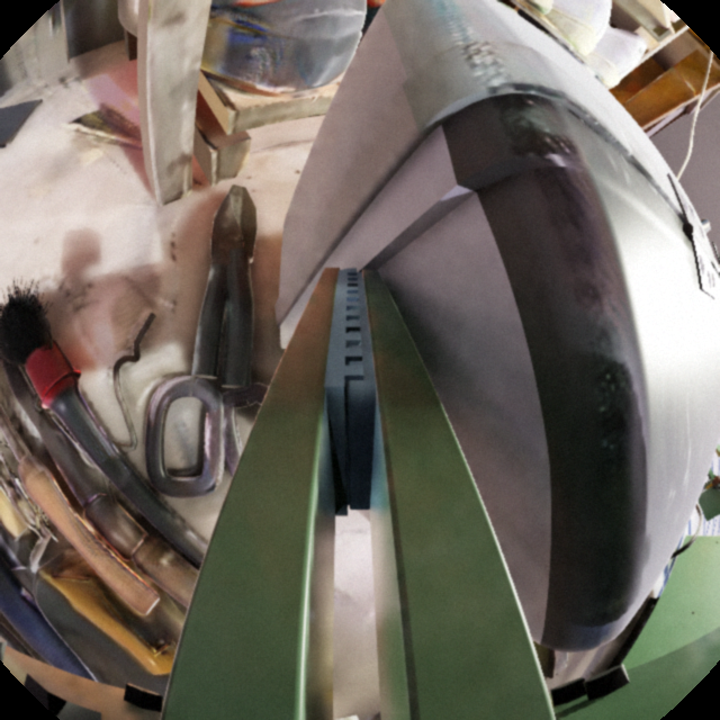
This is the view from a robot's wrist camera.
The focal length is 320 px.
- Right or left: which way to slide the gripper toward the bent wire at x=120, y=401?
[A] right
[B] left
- [B] left
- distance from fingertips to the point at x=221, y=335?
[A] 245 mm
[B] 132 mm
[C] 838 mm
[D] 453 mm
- [B] 132 mm
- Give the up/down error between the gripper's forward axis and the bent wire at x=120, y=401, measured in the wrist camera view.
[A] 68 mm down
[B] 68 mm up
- [A] 68 mm down
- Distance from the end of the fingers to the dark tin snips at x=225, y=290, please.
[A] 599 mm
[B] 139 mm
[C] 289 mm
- [B] 139 mm
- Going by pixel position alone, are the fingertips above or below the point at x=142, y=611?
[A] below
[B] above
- [B] above
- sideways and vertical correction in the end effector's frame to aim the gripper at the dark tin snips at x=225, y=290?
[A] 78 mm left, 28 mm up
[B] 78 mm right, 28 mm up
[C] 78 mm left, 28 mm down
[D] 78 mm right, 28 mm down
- [C] 78 mm left, 28 mm down
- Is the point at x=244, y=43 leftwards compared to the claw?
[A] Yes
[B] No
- [A] Yes
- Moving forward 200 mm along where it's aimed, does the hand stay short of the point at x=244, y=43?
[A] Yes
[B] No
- [B] No
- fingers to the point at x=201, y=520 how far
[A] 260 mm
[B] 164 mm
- [B] 164 mm
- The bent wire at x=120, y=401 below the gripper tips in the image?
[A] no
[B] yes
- [B] yes
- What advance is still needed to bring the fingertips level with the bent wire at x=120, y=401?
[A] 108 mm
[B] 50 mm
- [B] 50 mm
